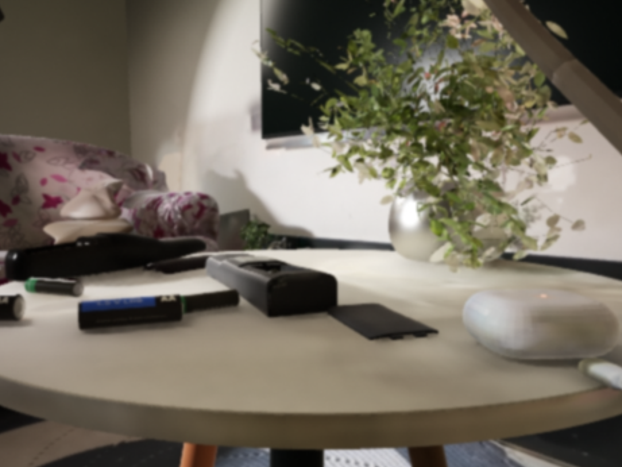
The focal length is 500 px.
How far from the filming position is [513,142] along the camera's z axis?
0.36m

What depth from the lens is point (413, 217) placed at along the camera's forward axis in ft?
1.52

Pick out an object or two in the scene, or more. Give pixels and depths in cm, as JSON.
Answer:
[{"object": "matte black remote", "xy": [285, 292], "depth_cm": 26.8}, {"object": "glossy black remote", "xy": [111, 254], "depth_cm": 41.2}, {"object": "leafy plant", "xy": [454, 131], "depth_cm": 40.0}, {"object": "black battery", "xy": [97, 319], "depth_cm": 23.6}, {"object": "white earbud case", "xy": [502, 323], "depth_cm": 19.7}]

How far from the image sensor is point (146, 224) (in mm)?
1963

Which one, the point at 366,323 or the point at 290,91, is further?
the point at 290,91

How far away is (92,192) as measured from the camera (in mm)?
2018

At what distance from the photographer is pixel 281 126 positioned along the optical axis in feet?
7.37

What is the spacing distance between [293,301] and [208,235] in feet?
5.80

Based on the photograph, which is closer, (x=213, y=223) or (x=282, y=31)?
(x=213, y=223)

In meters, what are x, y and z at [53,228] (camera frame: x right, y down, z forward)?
(-1.020, -0.019, 1.934)

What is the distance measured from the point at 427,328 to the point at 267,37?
2.25 m

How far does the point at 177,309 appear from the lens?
250 mm

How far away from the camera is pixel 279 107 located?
7.363 feet

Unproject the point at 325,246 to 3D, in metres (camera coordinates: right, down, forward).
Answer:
(0.061, 0.055, 2.186)

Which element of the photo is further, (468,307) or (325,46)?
(325,46)

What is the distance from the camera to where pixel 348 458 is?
3.960 feet

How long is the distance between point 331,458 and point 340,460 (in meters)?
0.03

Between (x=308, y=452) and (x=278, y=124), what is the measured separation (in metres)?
2.08
